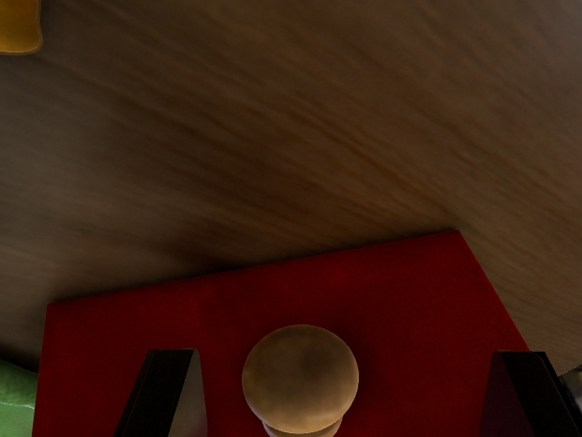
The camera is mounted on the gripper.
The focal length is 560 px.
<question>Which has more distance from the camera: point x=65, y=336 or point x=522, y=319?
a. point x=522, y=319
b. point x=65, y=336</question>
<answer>a.</answer>
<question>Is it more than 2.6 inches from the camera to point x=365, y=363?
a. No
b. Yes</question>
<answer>b.</answer>
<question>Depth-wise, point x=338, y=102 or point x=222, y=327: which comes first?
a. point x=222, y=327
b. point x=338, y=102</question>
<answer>b.</answer>
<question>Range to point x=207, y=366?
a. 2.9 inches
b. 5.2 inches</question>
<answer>b.</answer>
